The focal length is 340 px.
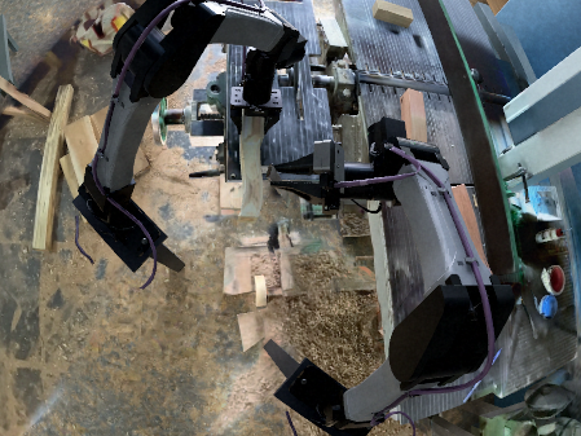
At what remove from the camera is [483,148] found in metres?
0.809

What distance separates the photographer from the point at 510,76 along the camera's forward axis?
3.441ft

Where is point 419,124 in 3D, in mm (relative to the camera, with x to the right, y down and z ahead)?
(323, -230, 795)

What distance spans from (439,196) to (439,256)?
0.263 feet

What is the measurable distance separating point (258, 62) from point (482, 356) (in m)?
0.558

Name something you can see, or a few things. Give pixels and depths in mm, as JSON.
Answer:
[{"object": "long pale wood plank", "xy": [43, 207], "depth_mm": 1399}]

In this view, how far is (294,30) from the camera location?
0.505 meters

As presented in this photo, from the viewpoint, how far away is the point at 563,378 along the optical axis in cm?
81.8

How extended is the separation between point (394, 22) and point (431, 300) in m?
0.974

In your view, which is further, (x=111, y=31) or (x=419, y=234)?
(x=111, y=31)

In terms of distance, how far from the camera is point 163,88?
0.366 meters

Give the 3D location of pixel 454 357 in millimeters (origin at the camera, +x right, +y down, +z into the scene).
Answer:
(165, 145, 304)

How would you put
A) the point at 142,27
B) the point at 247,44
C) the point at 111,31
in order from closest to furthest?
the point at 142,27
the point at 247,44
the point at 111,31

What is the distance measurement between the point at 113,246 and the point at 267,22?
51.0 cm

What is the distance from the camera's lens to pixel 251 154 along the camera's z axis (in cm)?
69.2

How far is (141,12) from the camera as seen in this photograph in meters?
0.327

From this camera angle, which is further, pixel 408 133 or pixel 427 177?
pixel 408 133

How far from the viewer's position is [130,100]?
367 millimetres
